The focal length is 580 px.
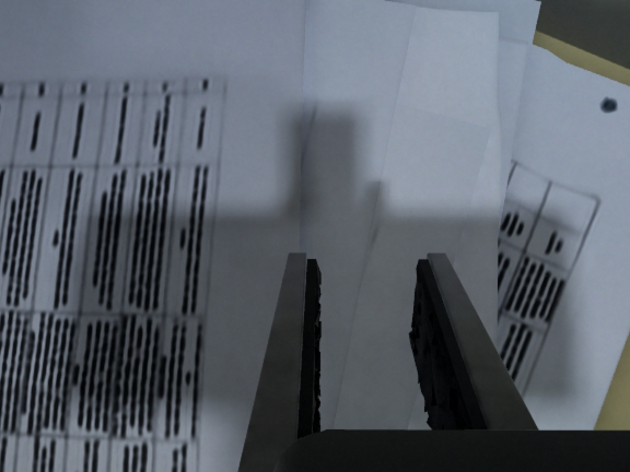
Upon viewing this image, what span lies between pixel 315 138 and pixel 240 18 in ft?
0.193

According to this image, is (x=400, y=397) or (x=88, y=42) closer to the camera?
(x=400, y=397)

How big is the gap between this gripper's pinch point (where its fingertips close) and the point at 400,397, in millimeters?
89

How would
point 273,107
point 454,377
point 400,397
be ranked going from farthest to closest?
point 273,107 → point 400,397 → point 454,377

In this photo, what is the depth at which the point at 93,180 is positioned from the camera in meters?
0.223

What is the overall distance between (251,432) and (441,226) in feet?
0.497

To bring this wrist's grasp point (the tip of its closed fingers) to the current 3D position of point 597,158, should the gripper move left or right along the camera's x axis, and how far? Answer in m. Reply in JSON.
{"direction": "right", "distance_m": 0.098}

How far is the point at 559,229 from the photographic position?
21.6 centimetres

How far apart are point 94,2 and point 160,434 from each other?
173 millimetres

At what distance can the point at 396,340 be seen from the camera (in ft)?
0.682

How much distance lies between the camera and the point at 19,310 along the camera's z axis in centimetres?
21.6

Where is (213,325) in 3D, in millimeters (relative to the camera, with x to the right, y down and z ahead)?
(-37, 32, 210)

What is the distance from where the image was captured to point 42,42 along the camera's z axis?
0.236 metres

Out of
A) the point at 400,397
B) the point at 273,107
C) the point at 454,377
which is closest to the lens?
the point at 454,377

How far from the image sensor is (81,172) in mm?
224

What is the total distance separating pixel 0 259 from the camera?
0.721ft

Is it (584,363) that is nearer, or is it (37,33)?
(584,363)

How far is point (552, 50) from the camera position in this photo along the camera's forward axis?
234 millimetres

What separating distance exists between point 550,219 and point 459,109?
5.4 centimetres

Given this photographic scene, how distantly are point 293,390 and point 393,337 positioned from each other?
12.9cm

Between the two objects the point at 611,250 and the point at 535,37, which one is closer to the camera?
the point at 611,250

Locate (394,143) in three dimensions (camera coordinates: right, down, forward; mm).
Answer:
(31, -36, 222)

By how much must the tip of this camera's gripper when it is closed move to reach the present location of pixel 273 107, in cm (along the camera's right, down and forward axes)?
(-2.7, -6.4, 9.7)

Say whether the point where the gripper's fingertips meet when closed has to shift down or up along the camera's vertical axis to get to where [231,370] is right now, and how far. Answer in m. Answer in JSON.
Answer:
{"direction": "down", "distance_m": 0.034}

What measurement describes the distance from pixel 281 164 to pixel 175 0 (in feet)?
0.273

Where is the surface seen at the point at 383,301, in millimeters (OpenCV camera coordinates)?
(25, 24, 211)

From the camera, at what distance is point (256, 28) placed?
23.1 cm
